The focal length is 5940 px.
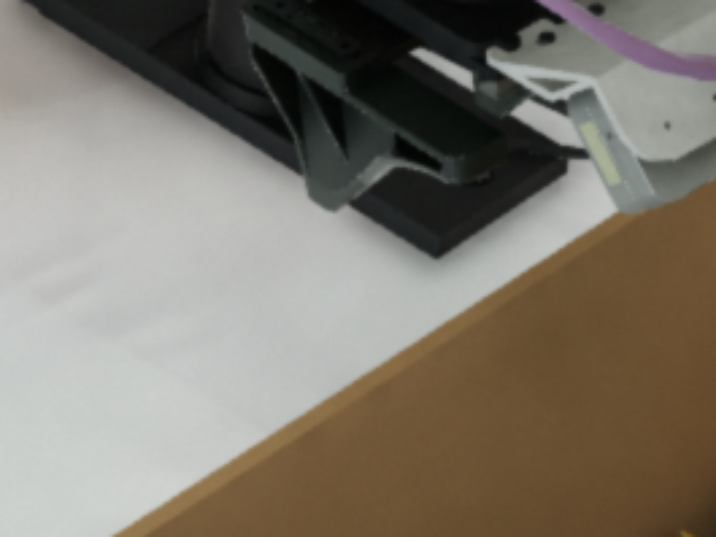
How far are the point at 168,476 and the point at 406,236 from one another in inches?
6.11

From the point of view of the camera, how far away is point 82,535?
198.9 cm

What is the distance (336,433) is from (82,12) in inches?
14.07

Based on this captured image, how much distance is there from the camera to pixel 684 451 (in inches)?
82.43

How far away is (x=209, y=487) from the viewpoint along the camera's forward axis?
72.07 inches

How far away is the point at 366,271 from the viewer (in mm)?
2111

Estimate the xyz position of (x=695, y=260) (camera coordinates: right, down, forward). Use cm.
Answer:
(11.5, -0.3, 202.7)

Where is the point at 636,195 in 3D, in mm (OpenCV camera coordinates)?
(82, -21, 1748)

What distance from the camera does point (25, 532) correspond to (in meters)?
1.99

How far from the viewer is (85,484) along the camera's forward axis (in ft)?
6.59

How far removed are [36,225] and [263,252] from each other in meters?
0.08

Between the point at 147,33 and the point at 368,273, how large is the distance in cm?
14.0

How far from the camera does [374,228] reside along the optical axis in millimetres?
2130

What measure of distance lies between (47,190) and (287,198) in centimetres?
8.7

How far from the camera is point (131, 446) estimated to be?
2.03 metres

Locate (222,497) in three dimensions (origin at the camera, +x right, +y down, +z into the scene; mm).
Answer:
(-42, 71, 1836)

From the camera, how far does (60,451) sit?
6.630ft
